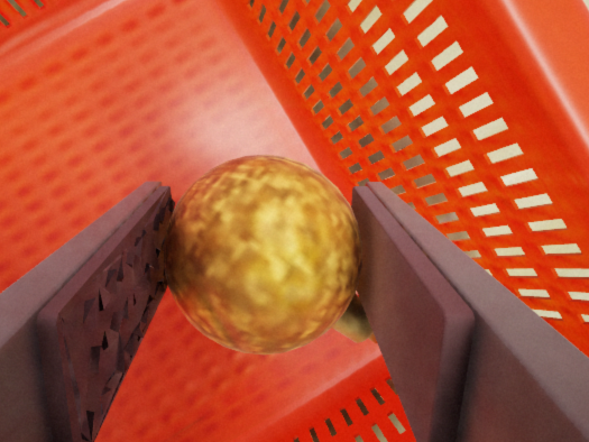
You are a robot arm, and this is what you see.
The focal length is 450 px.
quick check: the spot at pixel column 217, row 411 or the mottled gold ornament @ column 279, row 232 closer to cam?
the mottled gold ornament @ column 279, row 232
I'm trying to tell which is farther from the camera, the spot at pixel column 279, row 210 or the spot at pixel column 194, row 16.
the spot at pixel column 194, row 16
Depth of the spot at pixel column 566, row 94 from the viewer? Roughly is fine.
10 cm
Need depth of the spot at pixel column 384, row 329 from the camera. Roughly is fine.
7 cm
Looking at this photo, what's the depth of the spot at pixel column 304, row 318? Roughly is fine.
7 cm
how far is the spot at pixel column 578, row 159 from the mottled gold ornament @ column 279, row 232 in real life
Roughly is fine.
7 cm
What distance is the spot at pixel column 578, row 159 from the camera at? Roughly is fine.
10 cm
